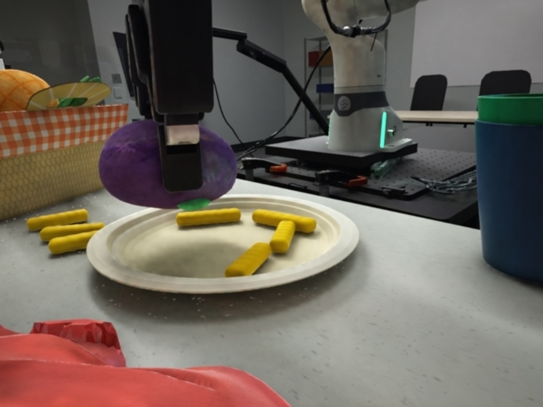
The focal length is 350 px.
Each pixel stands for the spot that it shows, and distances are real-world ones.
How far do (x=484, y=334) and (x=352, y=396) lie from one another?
0.070 metres

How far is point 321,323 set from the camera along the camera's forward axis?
0.537ft

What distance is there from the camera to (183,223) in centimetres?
28.0

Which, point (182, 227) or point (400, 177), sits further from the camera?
point (400, 177)

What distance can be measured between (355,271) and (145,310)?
0.118 metres

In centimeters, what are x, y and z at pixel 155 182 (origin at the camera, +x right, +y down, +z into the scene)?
(-6.6, -1.2, 20.2)

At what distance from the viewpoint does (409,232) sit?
0.262 meters

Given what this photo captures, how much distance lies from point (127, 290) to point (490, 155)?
209mm

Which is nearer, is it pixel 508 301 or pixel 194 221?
pixel 508 301

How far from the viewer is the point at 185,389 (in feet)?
0.202

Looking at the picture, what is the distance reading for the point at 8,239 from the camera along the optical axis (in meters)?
0.280

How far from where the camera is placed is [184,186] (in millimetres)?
202

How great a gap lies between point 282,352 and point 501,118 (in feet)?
0.501

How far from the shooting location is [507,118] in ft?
0.565

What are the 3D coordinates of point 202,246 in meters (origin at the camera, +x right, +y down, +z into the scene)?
(-0.048, 0.030, 0.246)

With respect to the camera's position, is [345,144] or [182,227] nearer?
[182,227]

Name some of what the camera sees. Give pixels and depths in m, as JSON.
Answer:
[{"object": "yellow toy chip", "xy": [259, 257], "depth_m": 0.207}, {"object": "green cup", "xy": [530, 109], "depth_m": 0.162}]

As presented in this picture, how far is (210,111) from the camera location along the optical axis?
17.4cm
